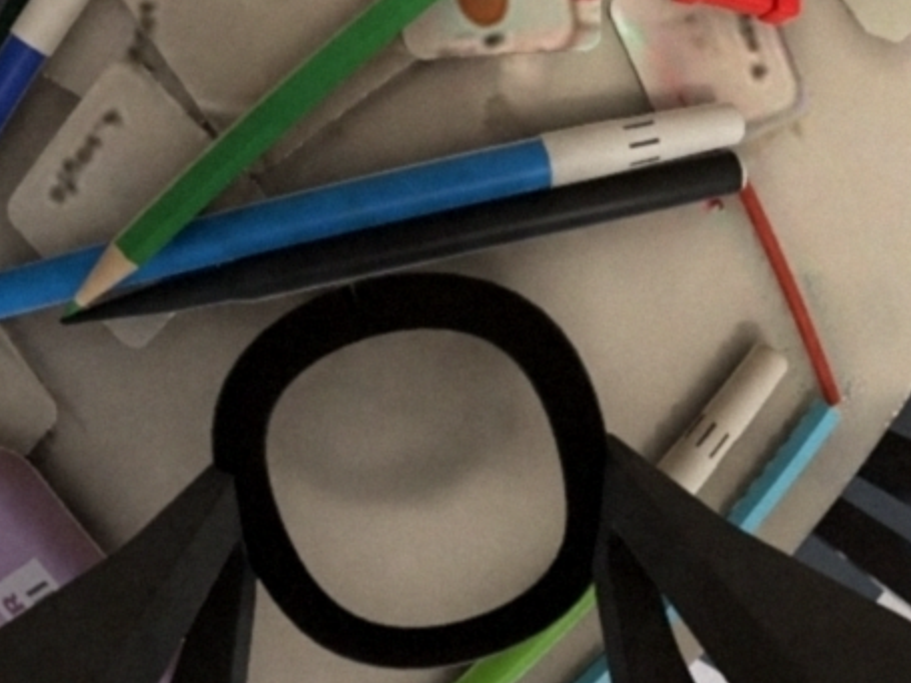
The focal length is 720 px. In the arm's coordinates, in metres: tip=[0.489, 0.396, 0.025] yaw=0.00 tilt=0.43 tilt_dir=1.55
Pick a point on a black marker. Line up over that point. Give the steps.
Black marker: pixel (453, 225)
Where the gripper would land: (415, 419)
Error right in the picture ≈ 0.007 m
Error up in the picture ≈ 0.037 m
Picture right, in the arm's axes = (cos(yaw), sin(yaw)) = (cos(0.00), sin(0.00)) = (1.000, 0.000)
Picture up, in the arm's axes = (-sin(yaw), cos(yaw)) = (0.000, 1.000)
Move = error right · picture right + error up · picture up = 0.007 · (1.000, 0.000) + 0.037 · (0.000, 1.000) = (0.007, 0.037) m
New position = tip + move = (0.489, 0.396) + (0.007, 0.037) = (0.496, 0.433) m
Length of the move = √(0.007² + 0.037²) = 0.038 m
Lined up already (within 0.02 m)? 0.038 ≥ 0.02, so no
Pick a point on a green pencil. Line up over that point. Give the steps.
Green pencil: pixel (253, 123)
Where the gripper would land: (415, 419)
Error right in the picture ≈ -0.026 m
Error up in the picture ≈ 0.055 m
Picture right, in the arm's axes = (cos(yaw), sin(yaw)) = (cos(0.00), sin(0.00)) = (1.000, 0.000)
Picture up, in the arm's axes = (-sin(yaw), cos(yaw)) = (0.000, 1.000)
Move = error right · picture right + error up · picture up = -0.026 · (1.000, 0.000) + 0.055 · (0.000, 1.000) = (-0.026, 0.055) m
New position = tip + move = (0.489, 0.396) + (-0.026, 0.055) = (0.463, 0.451) m
Length of the move = √((-0.026)² + 0.055²) = 0.061 m
Lined up already (within 0.02 m)? 0.061 ≥ 0.02, so no
